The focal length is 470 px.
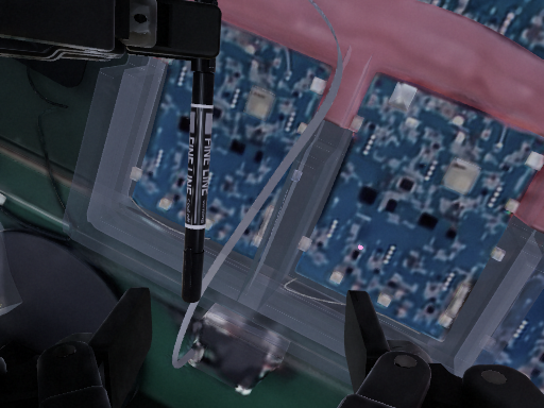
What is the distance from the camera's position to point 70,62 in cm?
39.5

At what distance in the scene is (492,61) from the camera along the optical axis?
0.258m

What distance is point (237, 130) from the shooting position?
32.2cm

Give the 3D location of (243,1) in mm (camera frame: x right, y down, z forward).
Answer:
(-17, -123, 289)

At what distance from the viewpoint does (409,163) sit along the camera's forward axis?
0.296 m

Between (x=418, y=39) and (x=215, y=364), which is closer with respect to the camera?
(x=418, y=39)

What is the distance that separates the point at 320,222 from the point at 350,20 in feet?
0.420

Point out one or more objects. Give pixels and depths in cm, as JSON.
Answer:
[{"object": "black marker pen", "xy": [199, 208], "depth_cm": 22.0}, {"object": "light grey cable", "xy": [320, 116], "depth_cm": 25.7}]

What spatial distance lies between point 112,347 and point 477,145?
24.0 centimetres

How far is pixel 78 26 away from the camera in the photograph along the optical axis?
0.153 m

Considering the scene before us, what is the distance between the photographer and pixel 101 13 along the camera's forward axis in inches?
6.27

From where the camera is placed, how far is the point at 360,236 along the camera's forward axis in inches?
12.41

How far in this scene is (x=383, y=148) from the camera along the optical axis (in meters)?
0.298

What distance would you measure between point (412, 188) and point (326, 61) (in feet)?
0.318

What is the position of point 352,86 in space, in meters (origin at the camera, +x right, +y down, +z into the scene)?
(0.048, -0.070, 0.284)

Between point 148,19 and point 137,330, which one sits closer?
point 137,330

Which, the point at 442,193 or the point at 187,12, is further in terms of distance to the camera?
the point at 442,193

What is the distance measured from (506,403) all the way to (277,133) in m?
0.240
